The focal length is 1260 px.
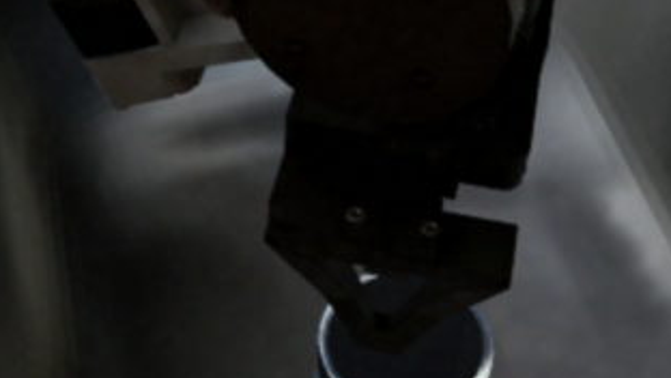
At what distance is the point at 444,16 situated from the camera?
236 millimetres

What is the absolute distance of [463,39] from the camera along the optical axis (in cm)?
23.8

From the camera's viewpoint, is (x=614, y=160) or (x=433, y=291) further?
(x=614, y=160)

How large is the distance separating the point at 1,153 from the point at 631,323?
10.29 inches

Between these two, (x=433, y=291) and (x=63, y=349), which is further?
(x=63, y=349)

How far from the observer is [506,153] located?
1.082 feet

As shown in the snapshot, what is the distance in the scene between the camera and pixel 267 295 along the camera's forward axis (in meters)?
0.52

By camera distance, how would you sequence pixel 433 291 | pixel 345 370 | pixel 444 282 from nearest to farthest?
pixel 444 282
pixel 433 291
pixel 345 370

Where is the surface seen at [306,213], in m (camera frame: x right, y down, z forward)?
(-0.008, 0.007, 0.339)

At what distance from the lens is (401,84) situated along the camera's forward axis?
0.825 ft

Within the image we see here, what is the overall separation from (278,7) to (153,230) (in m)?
0.30

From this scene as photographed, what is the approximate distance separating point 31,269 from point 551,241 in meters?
0.22

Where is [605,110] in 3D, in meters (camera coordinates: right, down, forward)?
(0.122, -0.035, 0.570)

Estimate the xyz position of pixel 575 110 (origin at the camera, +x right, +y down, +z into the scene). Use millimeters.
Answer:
(110, -36, 578)

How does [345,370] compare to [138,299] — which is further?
[138,299]

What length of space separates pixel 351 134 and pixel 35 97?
241 mm

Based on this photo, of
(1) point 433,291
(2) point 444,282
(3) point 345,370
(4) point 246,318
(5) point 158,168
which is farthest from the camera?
(5) point 158,168

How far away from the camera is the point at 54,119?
1.793 feet

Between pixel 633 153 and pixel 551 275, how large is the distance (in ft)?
0.23

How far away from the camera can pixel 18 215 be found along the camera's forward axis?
0.48 metres

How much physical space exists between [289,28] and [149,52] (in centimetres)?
13.6

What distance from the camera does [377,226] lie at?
0.34 metres

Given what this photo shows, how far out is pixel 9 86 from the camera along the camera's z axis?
1.675 feet
